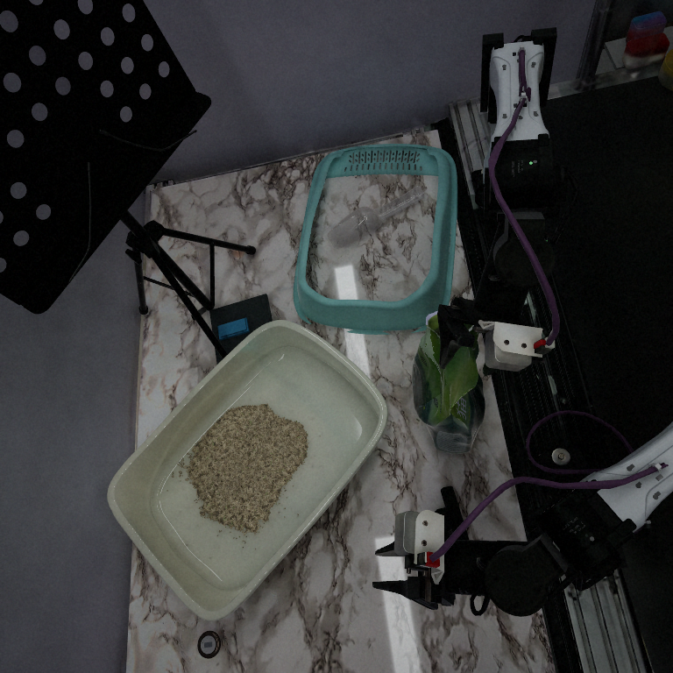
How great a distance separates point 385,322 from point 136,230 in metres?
0.478

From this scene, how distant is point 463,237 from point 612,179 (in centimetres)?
32.3

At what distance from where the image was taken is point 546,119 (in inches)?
47.58

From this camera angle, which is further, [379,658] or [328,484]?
[328,484]

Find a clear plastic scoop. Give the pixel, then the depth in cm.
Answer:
[364,224], 114.9 cm

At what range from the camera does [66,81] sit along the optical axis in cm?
109.8

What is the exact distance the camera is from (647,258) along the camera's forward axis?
1.042 m

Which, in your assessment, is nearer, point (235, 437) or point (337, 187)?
point (235, 437)

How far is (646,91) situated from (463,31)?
43.0 centimetres

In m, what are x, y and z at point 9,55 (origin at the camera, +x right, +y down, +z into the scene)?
(-0.355, -0.305, 0.596)

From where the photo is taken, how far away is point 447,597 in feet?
1.983

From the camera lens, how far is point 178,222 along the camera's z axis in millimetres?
1295

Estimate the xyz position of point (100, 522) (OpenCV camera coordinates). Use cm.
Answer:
(-41.4, 32.6, 96.1)

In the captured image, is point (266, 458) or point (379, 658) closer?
point (379, 658)

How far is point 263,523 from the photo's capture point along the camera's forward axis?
984 mm

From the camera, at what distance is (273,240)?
122.3 cm

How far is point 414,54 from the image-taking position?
3.765 feet

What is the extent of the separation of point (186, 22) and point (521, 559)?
1.054 meters
